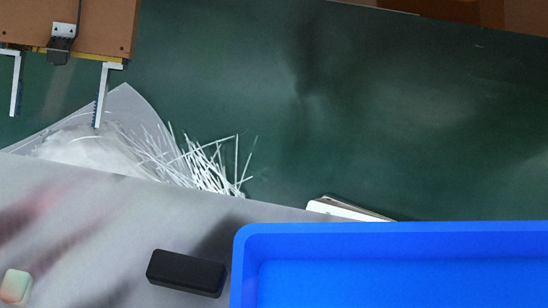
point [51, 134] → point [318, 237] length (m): 0.68
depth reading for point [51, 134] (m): 2.20
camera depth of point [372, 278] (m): 1.62
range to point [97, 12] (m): 2.08
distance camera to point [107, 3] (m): 2.08
